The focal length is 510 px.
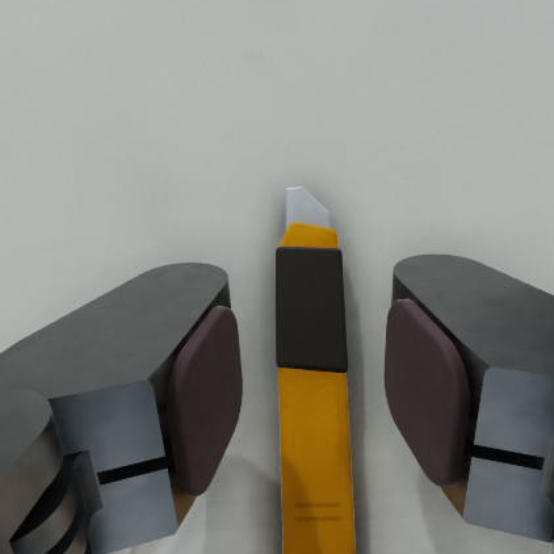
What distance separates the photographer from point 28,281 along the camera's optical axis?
156 millimetres

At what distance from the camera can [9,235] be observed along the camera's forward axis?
0.16m

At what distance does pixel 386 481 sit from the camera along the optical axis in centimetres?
13.4

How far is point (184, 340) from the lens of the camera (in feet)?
0.29

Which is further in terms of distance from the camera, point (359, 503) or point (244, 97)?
point (244, 97)

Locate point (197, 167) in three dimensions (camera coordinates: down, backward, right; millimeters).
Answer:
(-35, -164, -25)

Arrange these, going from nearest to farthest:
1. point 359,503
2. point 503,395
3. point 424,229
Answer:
point 503,395, point 359,503, point 424,229

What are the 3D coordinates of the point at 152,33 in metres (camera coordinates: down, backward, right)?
(-0.083, -0.179, -0.042)

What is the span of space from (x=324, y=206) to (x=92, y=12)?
109 millimetres

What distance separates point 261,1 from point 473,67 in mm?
76

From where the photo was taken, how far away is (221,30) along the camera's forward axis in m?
0.18

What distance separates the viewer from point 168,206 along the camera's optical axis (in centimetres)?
16.0

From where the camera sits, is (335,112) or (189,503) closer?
(189,503)

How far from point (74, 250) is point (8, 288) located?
0.86 inches

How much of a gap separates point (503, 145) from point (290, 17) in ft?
0.28

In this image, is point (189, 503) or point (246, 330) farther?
point (246, 330)

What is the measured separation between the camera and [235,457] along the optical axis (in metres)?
0.14

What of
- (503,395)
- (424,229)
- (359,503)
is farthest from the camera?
(424,229)

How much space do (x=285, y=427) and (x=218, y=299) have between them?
0.04 metres

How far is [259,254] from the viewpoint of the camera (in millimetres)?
154

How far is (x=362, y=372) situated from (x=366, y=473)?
2.7 cm

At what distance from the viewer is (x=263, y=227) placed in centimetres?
15.7

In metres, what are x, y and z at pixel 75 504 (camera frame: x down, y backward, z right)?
(0.033, -0.074, -0.029)
